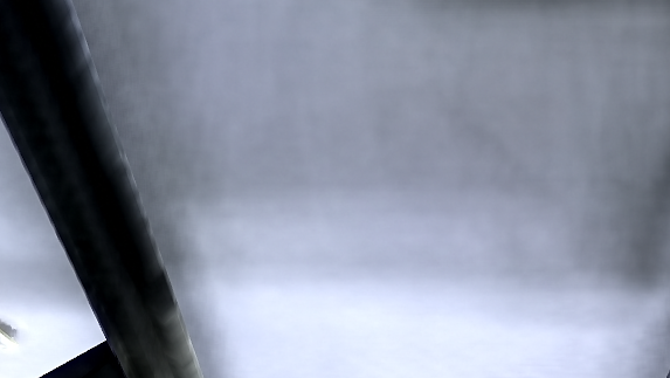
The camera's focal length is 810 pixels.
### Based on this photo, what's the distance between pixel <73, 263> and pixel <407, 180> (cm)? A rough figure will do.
Approximately 4 cm

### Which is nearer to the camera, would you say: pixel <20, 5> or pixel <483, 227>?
Pixel <20, 5>

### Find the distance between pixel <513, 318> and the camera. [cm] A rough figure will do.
Approximately 12 cm

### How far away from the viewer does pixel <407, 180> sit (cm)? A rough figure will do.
Approximately 10 cm

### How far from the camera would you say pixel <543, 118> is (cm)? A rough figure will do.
Approximately 9 cm

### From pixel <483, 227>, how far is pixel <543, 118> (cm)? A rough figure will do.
Approximately 2 cm

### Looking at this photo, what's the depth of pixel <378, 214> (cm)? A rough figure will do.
Approximately 11 cm

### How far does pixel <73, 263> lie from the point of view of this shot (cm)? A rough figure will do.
Approximately 9 cm

